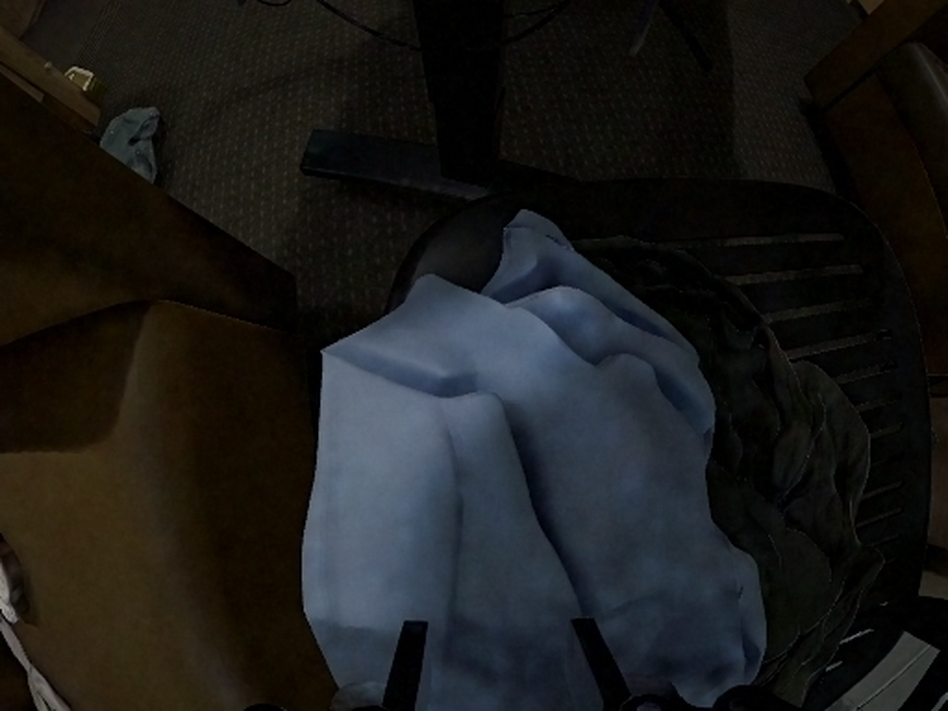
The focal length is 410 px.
the spot at pixel 861,289 alignment move from the gripper's centerline (cm; use signs: + is right and down) ... (27.7, -13.5)
the spot at pixel 126,550 left/right of gripper ... left
claw tip to the spot at pixel 395,361 distance (cm) ... 10.2
the spot at pixel 126,550 depth (cm) ... 22.5
gripper approach distance the spot at pixel 861,289 (cm) ... 10.2
